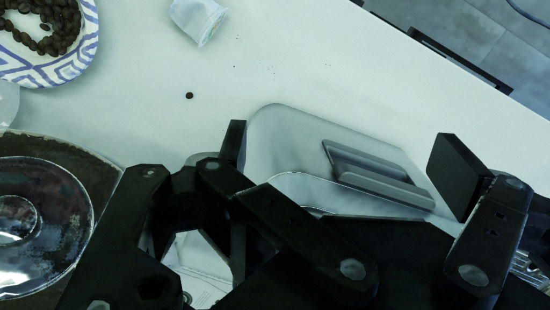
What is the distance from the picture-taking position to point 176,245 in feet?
1.773

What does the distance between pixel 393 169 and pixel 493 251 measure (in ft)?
1.051

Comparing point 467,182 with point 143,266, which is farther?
point 467,182

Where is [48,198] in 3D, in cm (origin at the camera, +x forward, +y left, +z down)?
(32.8, 21.5, 4.2)

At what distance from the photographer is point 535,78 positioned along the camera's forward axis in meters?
1.396

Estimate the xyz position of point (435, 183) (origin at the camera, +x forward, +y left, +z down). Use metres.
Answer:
(0.153, -0.071, 0.012)

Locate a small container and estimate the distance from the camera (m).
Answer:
[203,22], 0.349 m

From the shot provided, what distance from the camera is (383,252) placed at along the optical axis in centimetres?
8.6

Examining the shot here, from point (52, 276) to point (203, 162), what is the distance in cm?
28.9

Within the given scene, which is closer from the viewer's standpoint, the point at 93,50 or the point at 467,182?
the point at 467,182

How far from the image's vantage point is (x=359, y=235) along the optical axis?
9.2 cm

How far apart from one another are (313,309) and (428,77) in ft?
1.432

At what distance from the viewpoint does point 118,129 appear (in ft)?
1.449

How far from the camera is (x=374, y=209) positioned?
29.2cm

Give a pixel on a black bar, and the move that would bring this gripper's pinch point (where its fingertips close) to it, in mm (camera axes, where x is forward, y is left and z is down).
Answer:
[441,48], offset (375, -233, -158)

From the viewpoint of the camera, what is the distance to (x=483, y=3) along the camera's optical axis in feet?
4.049

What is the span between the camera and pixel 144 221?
0.286 ft

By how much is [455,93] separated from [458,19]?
99.4 centimetres
